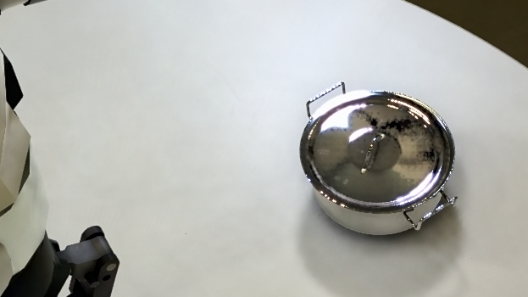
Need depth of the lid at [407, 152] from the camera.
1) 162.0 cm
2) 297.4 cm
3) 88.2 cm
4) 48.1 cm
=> 3
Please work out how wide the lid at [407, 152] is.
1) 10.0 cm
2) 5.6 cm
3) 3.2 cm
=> 1
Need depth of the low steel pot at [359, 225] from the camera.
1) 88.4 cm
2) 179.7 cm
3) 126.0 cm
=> 1
